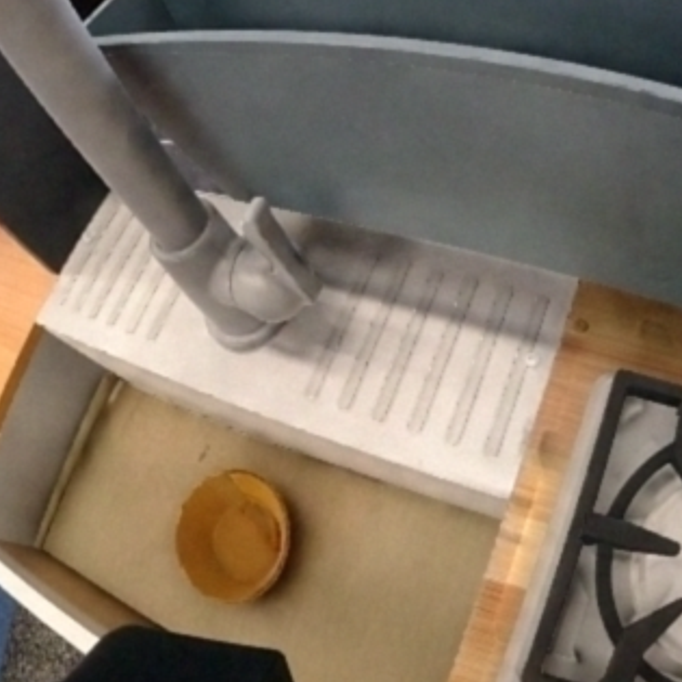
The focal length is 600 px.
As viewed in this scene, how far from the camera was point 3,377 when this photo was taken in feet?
1.20

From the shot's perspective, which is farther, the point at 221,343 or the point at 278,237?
the point at 221,343

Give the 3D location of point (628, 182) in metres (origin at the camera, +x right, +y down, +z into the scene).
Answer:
(0.079, -0.046, 0.150)

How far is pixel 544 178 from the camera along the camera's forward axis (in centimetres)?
16.9

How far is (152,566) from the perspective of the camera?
378 mm

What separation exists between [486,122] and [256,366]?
0.18m

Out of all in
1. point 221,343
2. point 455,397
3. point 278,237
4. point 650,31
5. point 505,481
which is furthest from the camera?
point 221,343

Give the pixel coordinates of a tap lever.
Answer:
(263, 269)

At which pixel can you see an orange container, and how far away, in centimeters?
(224, 555), 36.4 centimeters

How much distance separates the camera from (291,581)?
1.137 ft

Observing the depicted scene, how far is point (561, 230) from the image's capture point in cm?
19.3

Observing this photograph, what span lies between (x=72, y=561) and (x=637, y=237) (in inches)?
16.51

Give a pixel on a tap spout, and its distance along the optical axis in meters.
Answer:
[40, 20], 0.147 meters

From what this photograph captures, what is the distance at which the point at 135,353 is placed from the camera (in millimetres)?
333

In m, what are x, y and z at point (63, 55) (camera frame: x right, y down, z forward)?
(-0.091, -0.086, 0.160)

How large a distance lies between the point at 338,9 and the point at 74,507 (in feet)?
1.26

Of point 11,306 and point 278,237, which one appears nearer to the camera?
point 278,237

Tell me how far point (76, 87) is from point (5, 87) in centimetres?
18.6

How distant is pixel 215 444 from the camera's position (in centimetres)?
40.6

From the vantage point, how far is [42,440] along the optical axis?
15.74 inches
